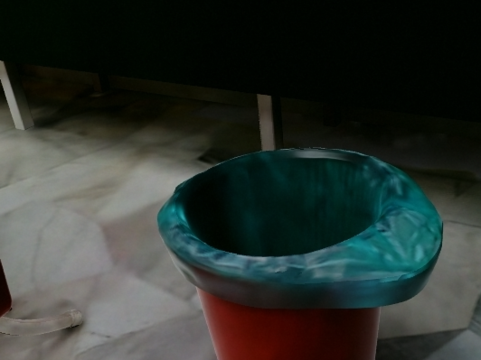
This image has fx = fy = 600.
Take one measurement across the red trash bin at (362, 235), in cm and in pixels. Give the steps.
Actual size ≈ 28.3 cm
Edge pixels: (206, 321), (442, 219)
Size in the image = √((442 - 206)² + (321 - 219)²) = 257 px
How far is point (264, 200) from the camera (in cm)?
80.1
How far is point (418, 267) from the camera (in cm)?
56.1
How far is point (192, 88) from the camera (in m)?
1.75
